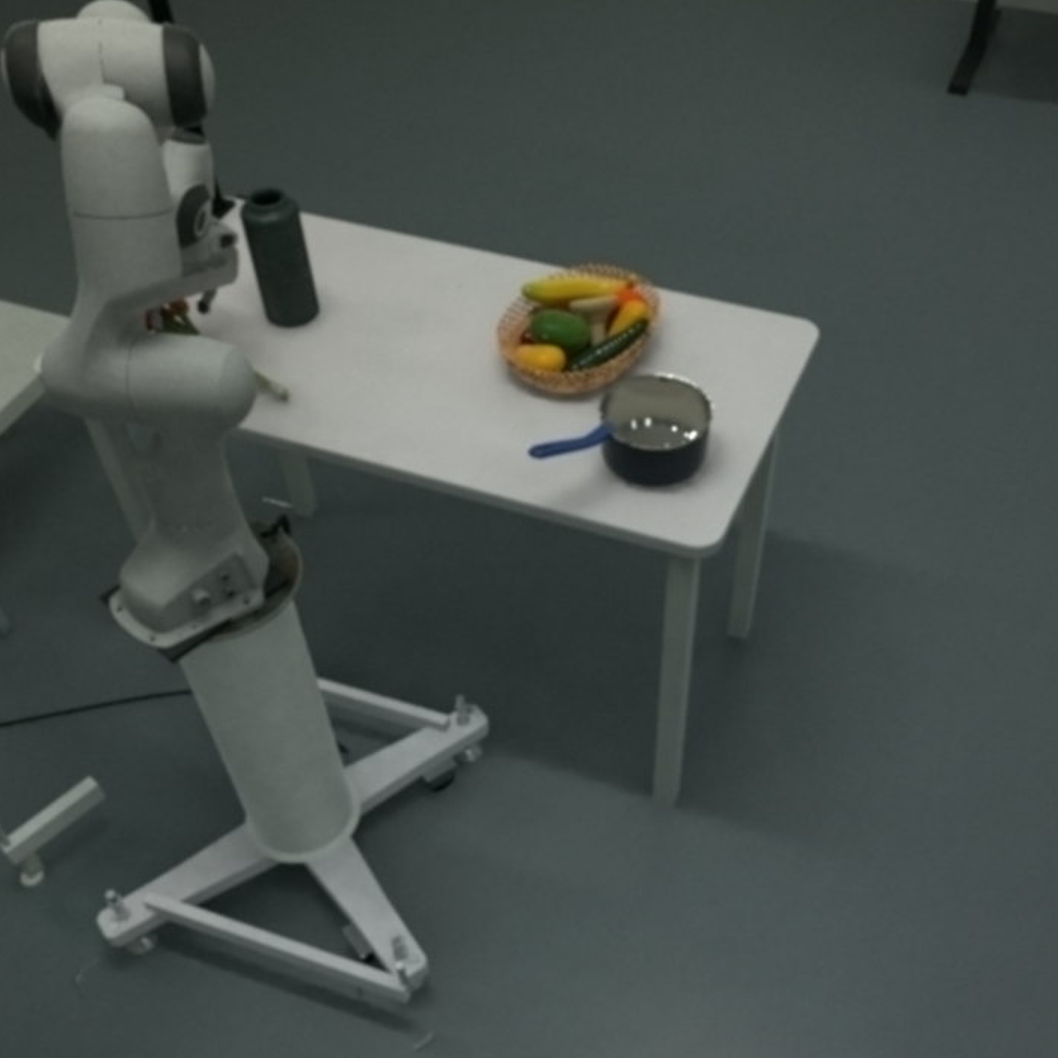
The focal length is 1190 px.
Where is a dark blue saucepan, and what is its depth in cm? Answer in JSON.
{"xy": [669, 422], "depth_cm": 185.8}
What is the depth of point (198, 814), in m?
2.33
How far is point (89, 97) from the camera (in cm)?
126.9
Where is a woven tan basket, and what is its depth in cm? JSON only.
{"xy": [624, 363], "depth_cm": 191.1}
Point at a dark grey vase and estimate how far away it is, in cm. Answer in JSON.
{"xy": [270, 208], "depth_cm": 187.5}
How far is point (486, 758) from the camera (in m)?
2.40
